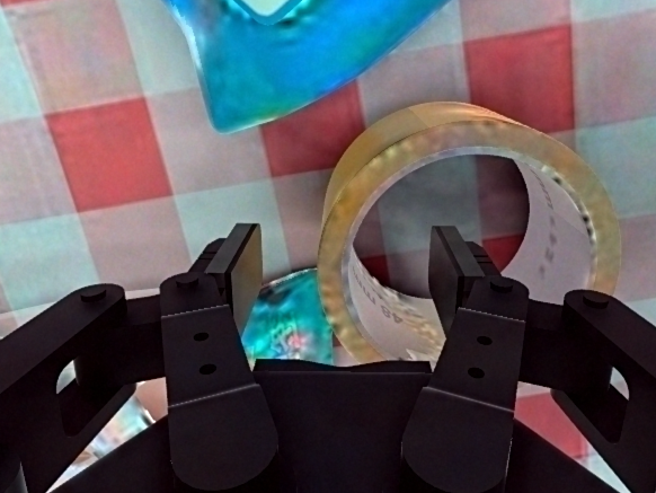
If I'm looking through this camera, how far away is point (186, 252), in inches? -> 8.2 in
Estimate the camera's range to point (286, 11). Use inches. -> 5.0 in
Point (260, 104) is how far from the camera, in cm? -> 14.2 cm
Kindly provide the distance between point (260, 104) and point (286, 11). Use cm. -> 2.8 cm
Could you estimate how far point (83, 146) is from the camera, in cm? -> 19.1 cm
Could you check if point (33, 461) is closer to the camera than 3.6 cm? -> no
